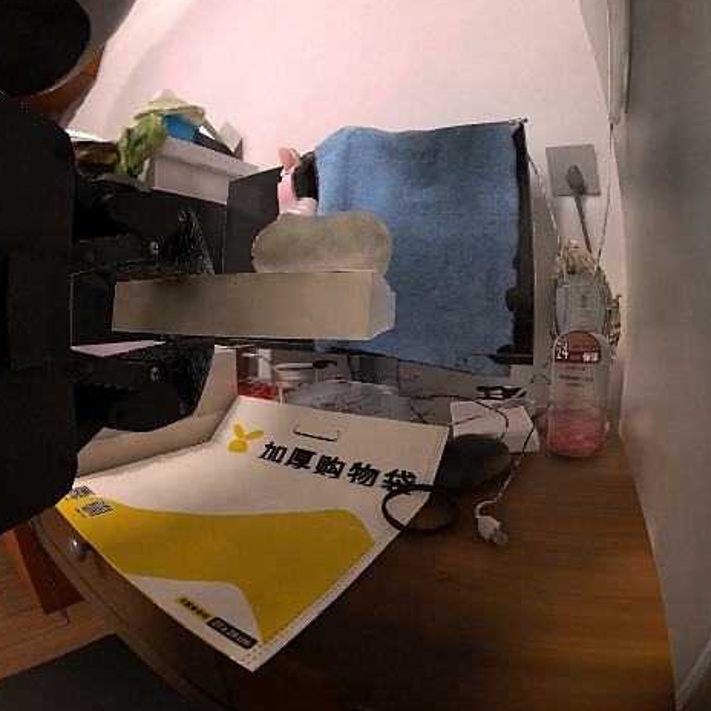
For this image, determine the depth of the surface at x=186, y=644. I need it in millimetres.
Approximately 248 millimetres.
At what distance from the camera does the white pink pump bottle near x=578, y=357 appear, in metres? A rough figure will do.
I'd estimate 0.37 metres.
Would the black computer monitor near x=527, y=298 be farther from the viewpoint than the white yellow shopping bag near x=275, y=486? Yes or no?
Yes
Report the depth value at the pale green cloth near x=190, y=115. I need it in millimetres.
677 millimetres.
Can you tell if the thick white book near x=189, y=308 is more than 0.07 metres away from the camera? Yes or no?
Yes
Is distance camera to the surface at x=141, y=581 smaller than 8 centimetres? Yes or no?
No
